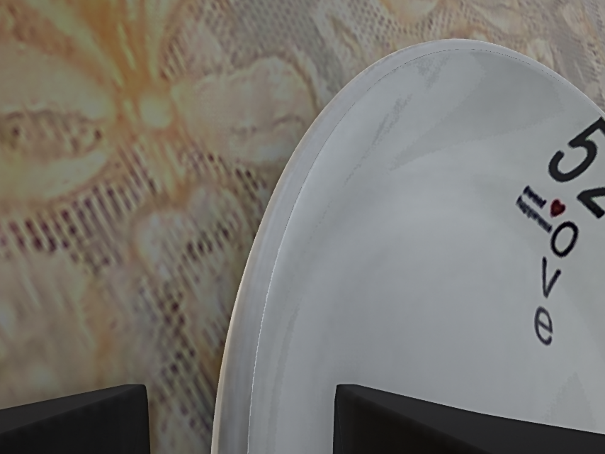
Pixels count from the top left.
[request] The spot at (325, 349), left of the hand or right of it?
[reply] right
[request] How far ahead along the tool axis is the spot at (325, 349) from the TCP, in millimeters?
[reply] 37
